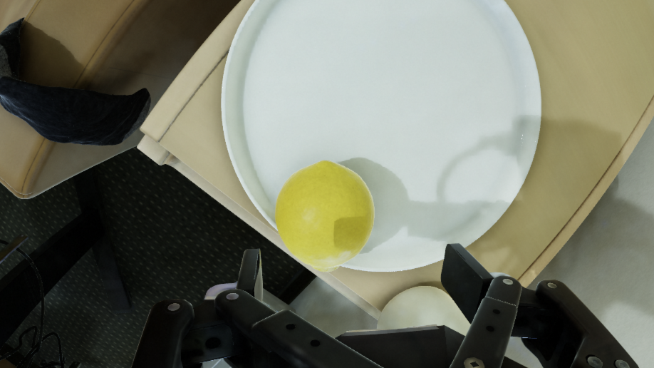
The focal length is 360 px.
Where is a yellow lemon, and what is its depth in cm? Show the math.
Location: (319, 198)
Edge pixels: (288, 177), (361, 250)
Apparent size = √((361 - 288)² + (250 - 177)²) = 103 px
True size ≈ 6.7 cm
Depth = focal length · true size / apparent size = 360 · 6.7 / 103 = 23.4 cm
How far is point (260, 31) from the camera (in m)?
0.225
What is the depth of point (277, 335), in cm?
8.9
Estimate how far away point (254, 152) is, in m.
0.260
